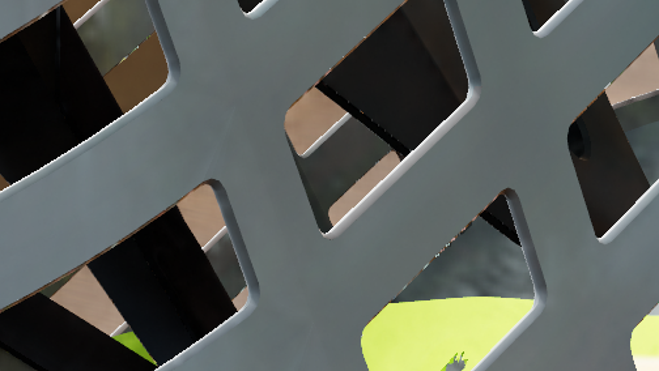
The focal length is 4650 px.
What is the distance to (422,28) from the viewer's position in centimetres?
48.3

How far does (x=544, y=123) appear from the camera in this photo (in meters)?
0.435

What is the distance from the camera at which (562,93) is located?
0.437 meters

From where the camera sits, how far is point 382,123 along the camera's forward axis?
49.1 cm

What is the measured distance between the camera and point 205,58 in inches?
15.61

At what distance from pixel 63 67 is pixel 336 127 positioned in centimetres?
25.1

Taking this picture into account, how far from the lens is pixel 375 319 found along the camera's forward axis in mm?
703

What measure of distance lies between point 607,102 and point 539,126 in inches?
3.47

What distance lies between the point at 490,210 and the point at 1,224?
0.123 metres

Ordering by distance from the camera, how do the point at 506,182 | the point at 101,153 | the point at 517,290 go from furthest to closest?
the point at 517,290 → the point at 506,182 → the point at 101,153

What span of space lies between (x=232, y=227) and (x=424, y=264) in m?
0.027

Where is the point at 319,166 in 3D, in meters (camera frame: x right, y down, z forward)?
(-0.002, -0.003, 0.791)

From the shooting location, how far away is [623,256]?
446 millimetres

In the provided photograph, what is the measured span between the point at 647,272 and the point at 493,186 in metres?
0.027

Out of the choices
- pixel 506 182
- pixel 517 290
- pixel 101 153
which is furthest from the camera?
pixel 517 290

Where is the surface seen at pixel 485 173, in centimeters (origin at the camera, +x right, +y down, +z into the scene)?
(1.4, -0.1, 42.9)

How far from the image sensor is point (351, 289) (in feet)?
1.359

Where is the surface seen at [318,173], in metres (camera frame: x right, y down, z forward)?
(-0.002, -0.002, 0.791)

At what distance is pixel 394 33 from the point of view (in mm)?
480

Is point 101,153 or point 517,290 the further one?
point 517,290

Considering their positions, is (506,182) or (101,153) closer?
(101,153)

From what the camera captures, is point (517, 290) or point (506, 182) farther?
point (517, 290)
